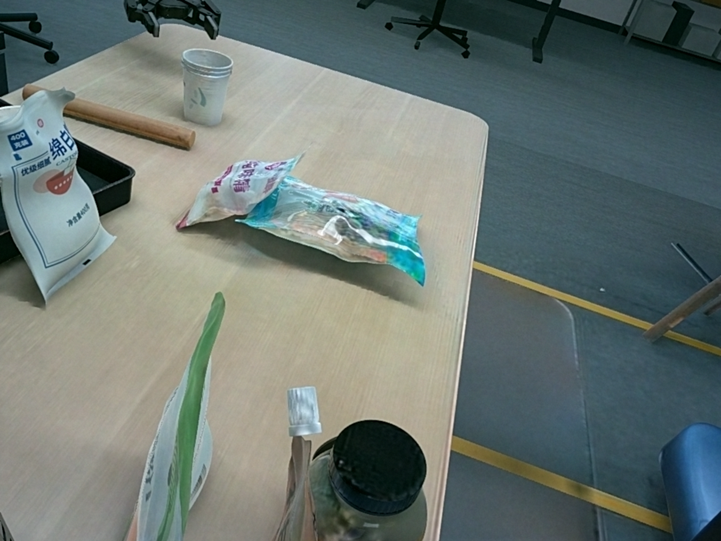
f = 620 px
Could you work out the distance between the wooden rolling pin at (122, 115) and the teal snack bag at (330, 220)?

37.0 cm.

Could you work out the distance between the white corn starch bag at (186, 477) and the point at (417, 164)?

77.6 cm.

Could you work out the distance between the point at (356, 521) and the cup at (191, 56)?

75.7 cm.

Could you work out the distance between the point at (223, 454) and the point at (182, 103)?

66.5 cm.

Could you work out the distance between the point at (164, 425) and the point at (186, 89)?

67.0 cm.

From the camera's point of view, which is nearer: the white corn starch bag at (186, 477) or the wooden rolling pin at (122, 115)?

The white corn starch bag.

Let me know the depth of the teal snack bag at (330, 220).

70.0 cm.

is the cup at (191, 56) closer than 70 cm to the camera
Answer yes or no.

No.

